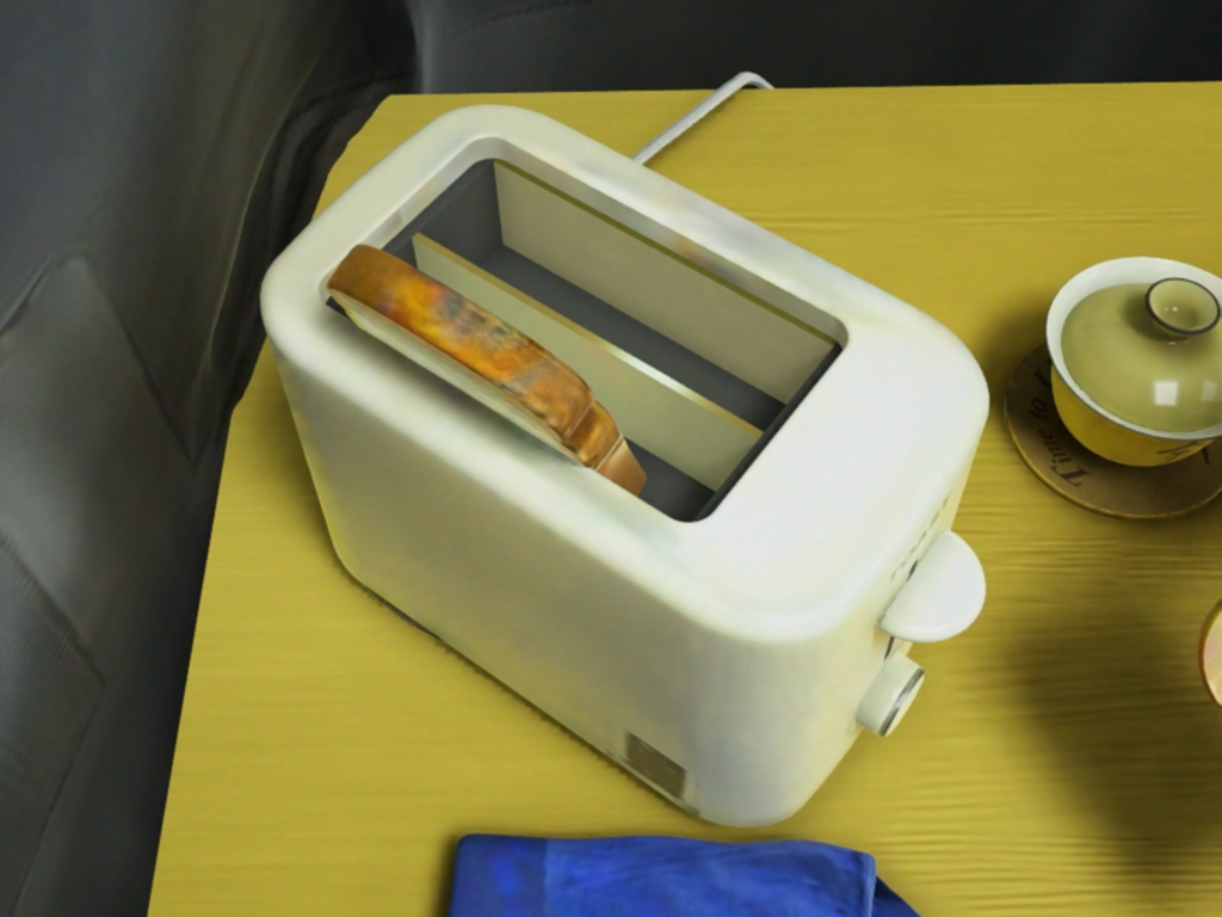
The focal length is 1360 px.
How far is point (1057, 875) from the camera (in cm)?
48.3
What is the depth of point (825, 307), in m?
0.415
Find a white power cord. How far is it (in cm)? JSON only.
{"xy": [667, 137], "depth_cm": 64.3}
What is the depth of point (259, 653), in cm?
53.3
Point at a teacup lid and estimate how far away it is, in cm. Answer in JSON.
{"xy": [1170, 346], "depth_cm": 52.0}
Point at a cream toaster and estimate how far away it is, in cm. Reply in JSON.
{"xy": [782, 493], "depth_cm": 37.9}
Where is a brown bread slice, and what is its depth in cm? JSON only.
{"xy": [466, 350], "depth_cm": 35.1}
